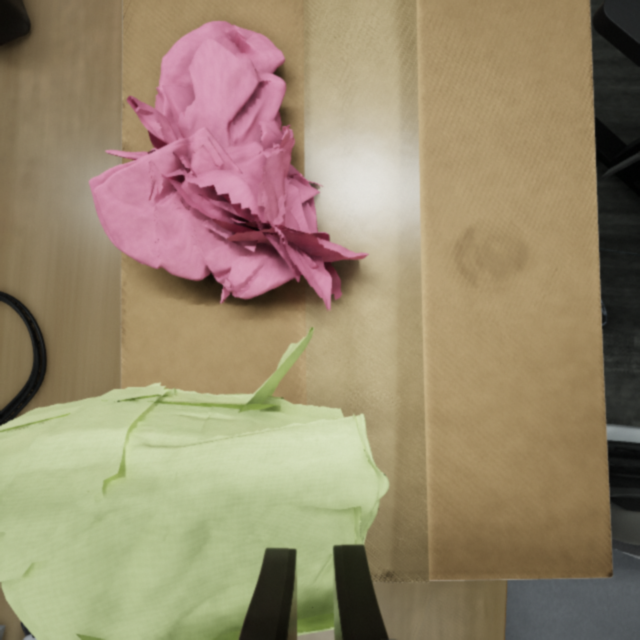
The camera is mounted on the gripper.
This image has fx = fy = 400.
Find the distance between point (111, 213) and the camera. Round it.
around 25 centimeters
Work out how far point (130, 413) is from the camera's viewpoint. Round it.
around 15 centimeters
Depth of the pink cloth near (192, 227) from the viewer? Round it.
around 25 centimeters
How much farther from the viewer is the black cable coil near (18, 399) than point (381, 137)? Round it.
around 28 centimeters
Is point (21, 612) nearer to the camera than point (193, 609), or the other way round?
point (21, 612)
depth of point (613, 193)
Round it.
around 125 centimeters
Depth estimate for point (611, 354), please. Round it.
around 123 centimeters
